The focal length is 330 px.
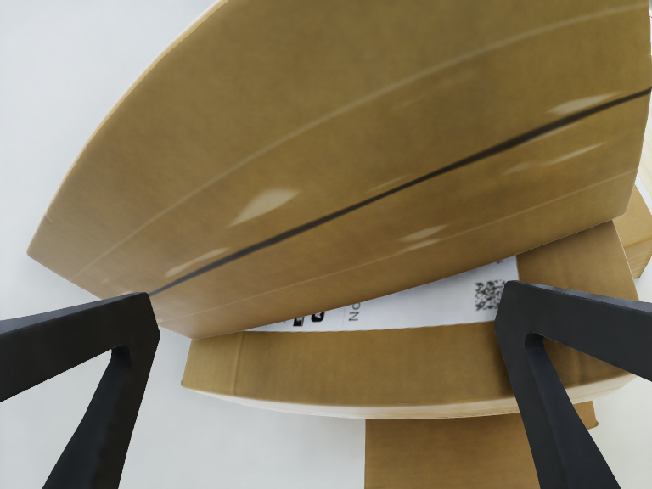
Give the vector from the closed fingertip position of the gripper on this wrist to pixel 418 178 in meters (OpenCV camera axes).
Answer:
(0.019, -0.030, -0.012)

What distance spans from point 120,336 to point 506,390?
3.82 inches

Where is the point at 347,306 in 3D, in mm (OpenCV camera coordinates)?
(8, 23, 119)

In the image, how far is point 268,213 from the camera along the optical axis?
0.074 m

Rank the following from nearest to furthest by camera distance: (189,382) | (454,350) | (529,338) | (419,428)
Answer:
(529,338) < (454,350) < (189,382) < (419,428)

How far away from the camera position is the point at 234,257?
0.293 ft

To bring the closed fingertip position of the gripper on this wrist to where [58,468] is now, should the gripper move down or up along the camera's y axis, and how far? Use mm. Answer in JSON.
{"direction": "down", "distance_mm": 31}

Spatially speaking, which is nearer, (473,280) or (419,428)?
(473,280)

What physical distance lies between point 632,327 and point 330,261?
0.073 meters

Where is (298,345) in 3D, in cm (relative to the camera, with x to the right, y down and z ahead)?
(-1.1, 3.9, 12.3)

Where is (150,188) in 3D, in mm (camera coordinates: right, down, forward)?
(-40, -13, 67)

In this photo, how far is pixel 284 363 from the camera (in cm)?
12.2

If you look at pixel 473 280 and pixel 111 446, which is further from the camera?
pixel 473 280

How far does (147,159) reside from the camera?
6.1 cm

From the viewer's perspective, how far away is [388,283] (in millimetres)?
103

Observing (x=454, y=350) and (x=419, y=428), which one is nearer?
(x=454, y=350)

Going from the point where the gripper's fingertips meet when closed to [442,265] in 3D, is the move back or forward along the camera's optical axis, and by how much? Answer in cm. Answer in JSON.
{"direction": "forward", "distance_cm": 1.8}

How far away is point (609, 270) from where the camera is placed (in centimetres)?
7.1

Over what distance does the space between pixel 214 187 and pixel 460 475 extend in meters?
0.185

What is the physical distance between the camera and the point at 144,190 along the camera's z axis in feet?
0.222

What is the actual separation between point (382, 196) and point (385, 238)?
0.62 inches

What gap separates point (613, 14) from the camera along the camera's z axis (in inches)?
1.19

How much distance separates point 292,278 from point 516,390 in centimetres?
7.0

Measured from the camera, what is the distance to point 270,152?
0.060 m

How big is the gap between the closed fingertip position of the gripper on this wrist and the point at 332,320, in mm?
45

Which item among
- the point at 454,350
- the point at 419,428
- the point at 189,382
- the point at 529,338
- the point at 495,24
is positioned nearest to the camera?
the point at 495,24

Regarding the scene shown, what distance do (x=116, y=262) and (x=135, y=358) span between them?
0.144ft
